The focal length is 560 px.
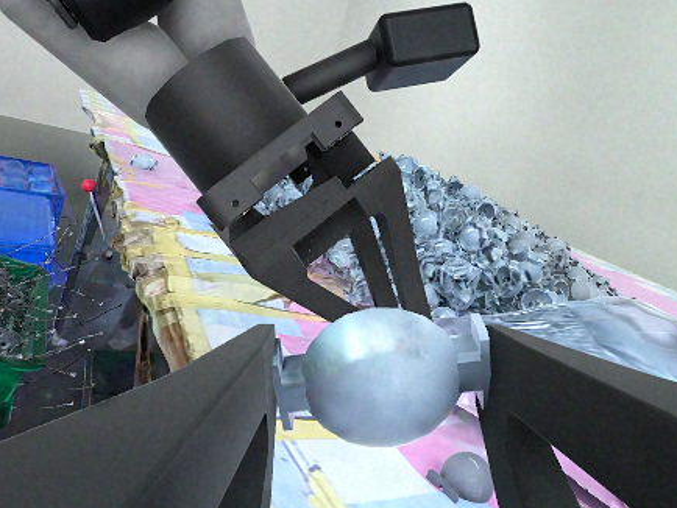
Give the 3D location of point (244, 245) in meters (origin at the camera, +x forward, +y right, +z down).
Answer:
(0.195, -0.033, -0.003)

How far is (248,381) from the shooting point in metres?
0.061

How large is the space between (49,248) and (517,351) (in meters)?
1.535

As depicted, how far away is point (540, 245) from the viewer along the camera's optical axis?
63.2 centimetres

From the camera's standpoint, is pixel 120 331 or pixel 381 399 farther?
pixel 120 331

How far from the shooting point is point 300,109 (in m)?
0.228

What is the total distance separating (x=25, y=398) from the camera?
4.340ft

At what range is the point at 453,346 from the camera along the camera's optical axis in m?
0.083

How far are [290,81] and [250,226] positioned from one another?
7.5 centimetres

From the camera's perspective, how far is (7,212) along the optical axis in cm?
155.3

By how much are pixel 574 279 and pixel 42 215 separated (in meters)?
1.521

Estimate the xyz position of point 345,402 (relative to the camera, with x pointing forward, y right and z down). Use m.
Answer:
(0.080, 0.001, 0.021)

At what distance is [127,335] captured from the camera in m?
1.744

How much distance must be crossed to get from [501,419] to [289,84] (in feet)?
0.616

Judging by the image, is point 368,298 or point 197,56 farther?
point 368,298

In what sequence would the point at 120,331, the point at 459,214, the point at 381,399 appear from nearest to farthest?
the point at 381,399, the point at 459,214, the point at 120,331

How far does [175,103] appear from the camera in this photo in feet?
0.694
